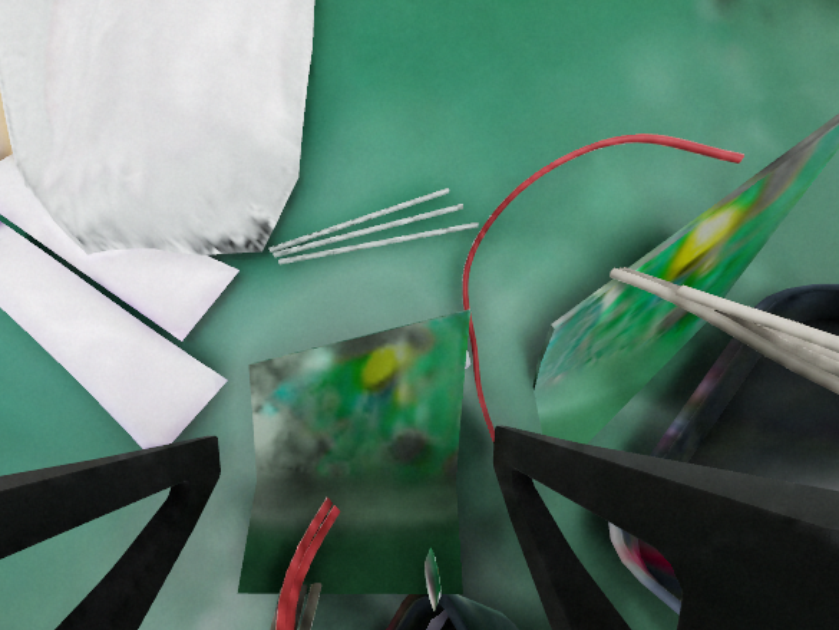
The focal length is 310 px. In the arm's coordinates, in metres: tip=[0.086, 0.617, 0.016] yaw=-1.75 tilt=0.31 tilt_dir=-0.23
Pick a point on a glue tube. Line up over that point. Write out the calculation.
Glue tube: at (171, 300)
Where the gripper would land: (361, 435)
Error right in the image ≈ -0.075 m
Error up in the image ≈ 0.053 m
Image right, in the arm's axes = (cos(yaw), sin(yaw)) = (cos(-1.75), sin(-1.75)) = (-0.178, -0.984)
Image up, in the arm's axes = (-sin(yaw), cos(yaw)) = (0.984, -0.178)
Move = error right * image right + error up * image up = -0.075 * (-0.178, -0.984) + 0.053 * (0.984, -0.178) = (0.066, 0.064) m
Goal = tip + move = (0.086, 0.617) + (0.066, 0.064) = (0.152, 0.681) m
Distance to move = sqrt(0.066^2 + 0.064^2) = 0.092 m
Lined up already (within 0.02 m)? 0.092 >= 0.02, so no
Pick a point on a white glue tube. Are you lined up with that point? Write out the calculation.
White glue tube: at (165, 399)
Where the gripper would land: (361, 435)
Error right in the image ≈ -0.074 m
Error up in the image ≈ 0.014 m
Image right, in the arm's axes = (cos(yaw), sin(yaw)) = (cos(-1.75), sin(-1.75)) = (-0.178, -0.984)
Image up, in the arm's axes = (-sin(yaw), cos(yaw)) = (0.984, -0.178)
Move = error right * image right + error up * image up = -0.074 * (-0.178, -0.984) + 0.014 * (0.984, -0.178) = (0.027, 0.070) m
Goal = tip + move = (0.086, 0.617) + (0.027, 0.070) = (0.113, 0.687) m
Distance to move = sqrt(0.027^2 + 0.070^2) = 0.075 m
Lined up (within 0.02 m)? 0.075 >= 0.02, so no
